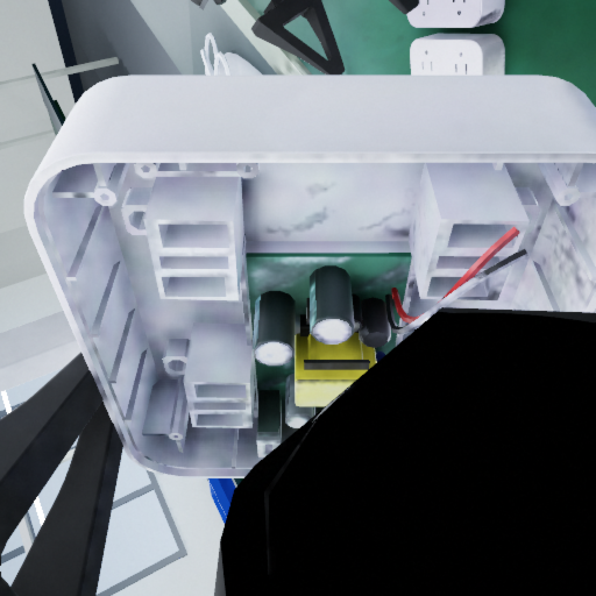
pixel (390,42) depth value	59.4 centimeters
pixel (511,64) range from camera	47.0 centimeters
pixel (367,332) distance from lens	11.8 centimeters
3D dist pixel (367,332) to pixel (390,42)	55.4 centimeters
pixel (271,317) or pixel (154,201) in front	pixel (154,201)
